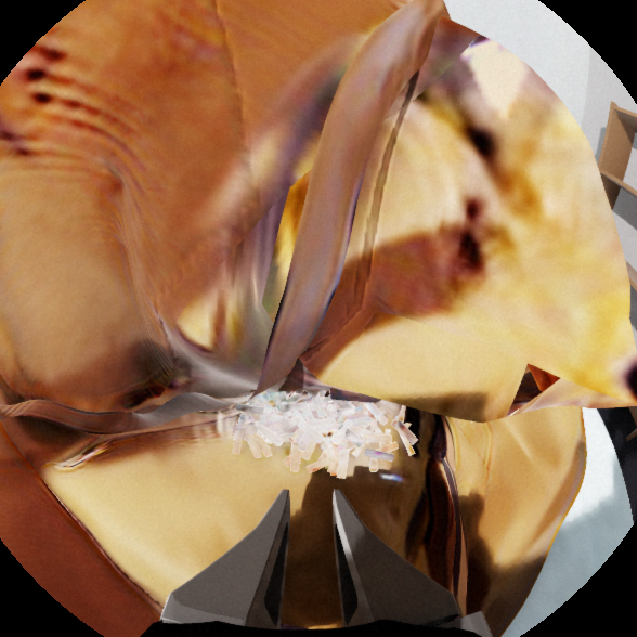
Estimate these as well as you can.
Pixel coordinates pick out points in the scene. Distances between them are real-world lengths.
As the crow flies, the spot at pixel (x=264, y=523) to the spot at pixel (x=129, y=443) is 11.5 cm.
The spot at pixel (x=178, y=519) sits 9.5 cm from the camera.
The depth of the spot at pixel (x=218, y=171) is 5.9 cm.
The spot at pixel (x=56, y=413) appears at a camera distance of 9.0 cm.
